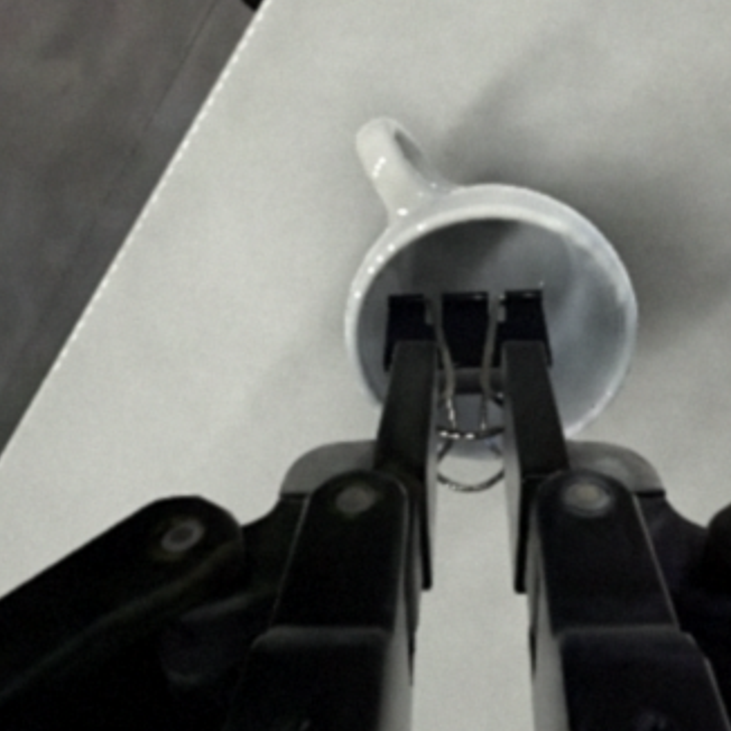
Query: From the camera, how far is point column 456, row 308? Tell me briefly.
Result: Estimated at 14.0 cm.
Query: Can you tell how far point column 660, row 312 is from the camera? Tell me briefly.
Result: About 18.3 cm.
Query: Please report the distance between the lens and point column 395, row 158. Tell me briefly.
Result: Somewhere near 13.3 cm.
